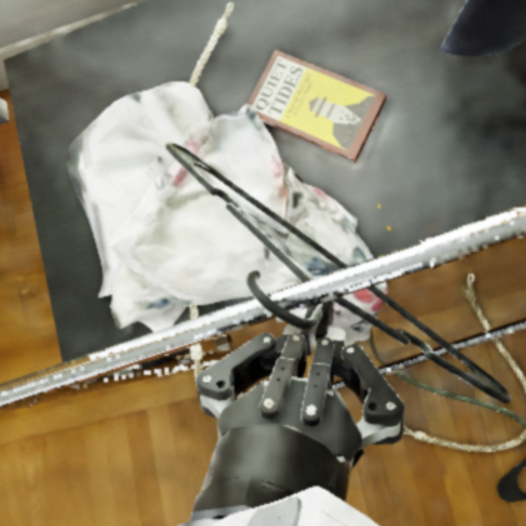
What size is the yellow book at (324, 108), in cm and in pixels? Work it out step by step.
Real span ≈ 18.6 cm
Endpoints: (259, 79), (371, 129)
Span in the image = √((371 - 259)² + (129 - 79)²) = 123 px
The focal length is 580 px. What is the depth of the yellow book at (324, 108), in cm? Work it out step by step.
Depth = focal length × real span / span in the image = 580 × 18.6 / 123 = 87.7 cm
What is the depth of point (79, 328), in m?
0.86
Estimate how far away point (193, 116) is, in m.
0.86
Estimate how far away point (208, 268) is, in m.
0.78
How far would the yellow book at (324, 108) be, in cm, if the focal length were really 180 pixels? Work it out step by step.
Depth = focal length × real span / span in the image = 180 × 18.6 / 123 = 27.2 cm
